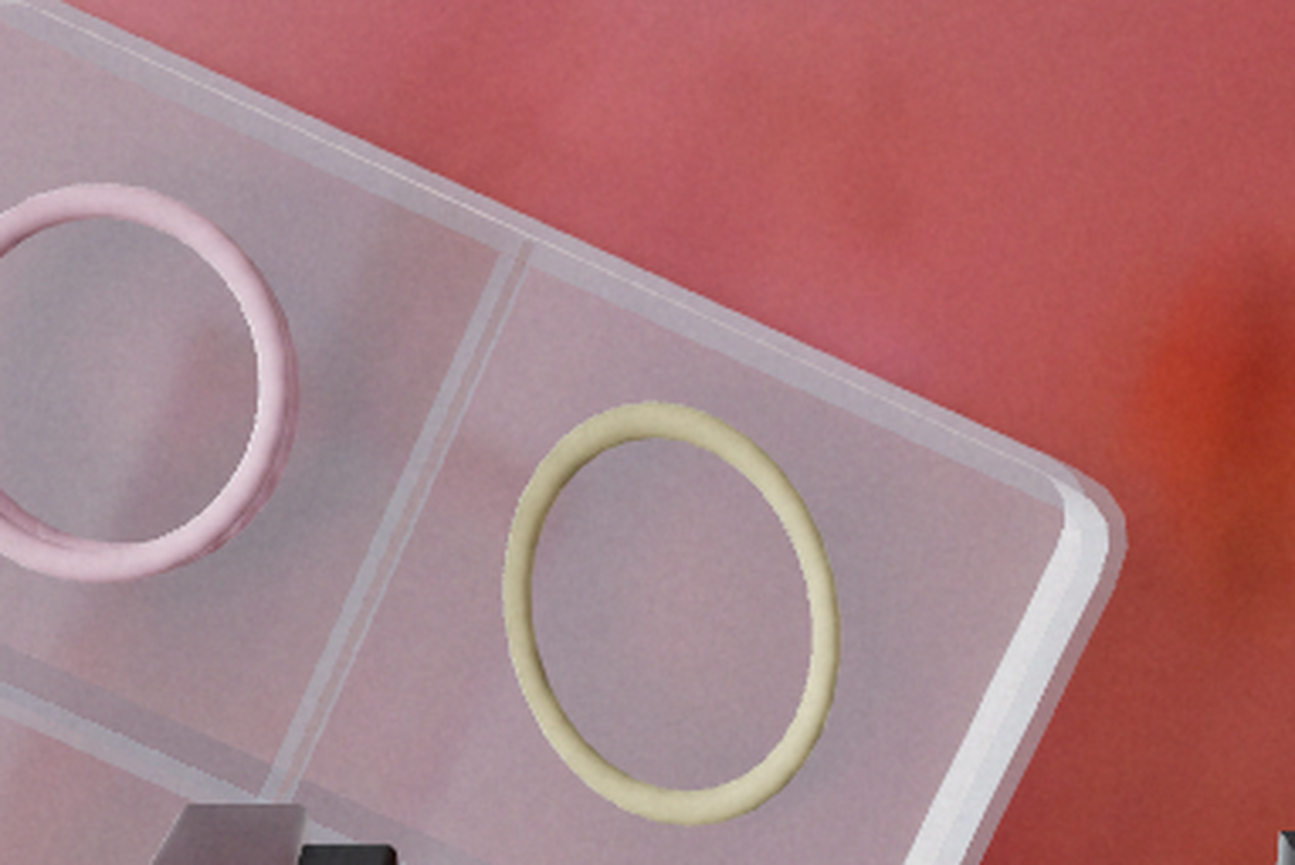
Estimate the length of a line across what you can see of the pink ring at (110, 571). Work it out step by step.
Physical span ≈ 2.1 cm
Edges: (101, 184), (101, 583)
Span in the image = 583 - 184 = 399 px
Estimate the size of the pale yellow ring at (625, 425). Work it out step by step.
Physical span ≈ 2.3 cm
Edges: (646, 404), (698, 823)
Span in the image = √((698 - 646)² + (823 - 404)²) = 422 px
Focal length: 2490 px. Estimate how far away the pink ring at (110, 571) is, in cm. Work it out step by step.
Depth = focal length · physical span / span in the image = 2490 · 2.1 / 399 = 13.1 cm
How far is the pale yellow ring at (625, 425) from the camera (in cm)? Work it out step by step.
Depth = focal length · physical span / span in the image = 2490 · 2.3 / 422 = 13.6 cm
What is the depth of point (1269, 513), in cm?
13.5
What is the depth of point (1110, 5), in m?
0.132
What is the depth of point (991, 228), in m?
0.134
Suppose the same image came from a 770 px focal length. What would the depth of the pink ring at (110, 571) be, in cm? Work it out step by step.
Depth = focal length · physical span / span in the image = 770 · 2.1 / 399 = 4.1 cm
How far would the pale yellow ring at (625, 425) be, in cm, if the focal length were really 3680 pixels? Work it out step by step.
Depth = focal length · physical span / span in the image = 3680 · 2.3 / 422 = 20.1 cm
